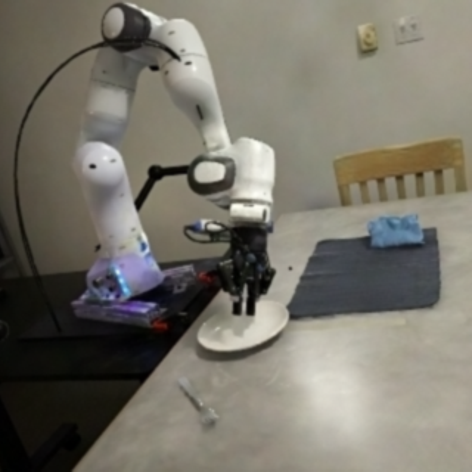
From where the camera stands, is the fork or the chair at (404, 157) closer?
=> fork
Estimate the distance from the camera to the dark blue table mat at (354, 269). (Unit: metres) No need to be exact.
=> 1.4
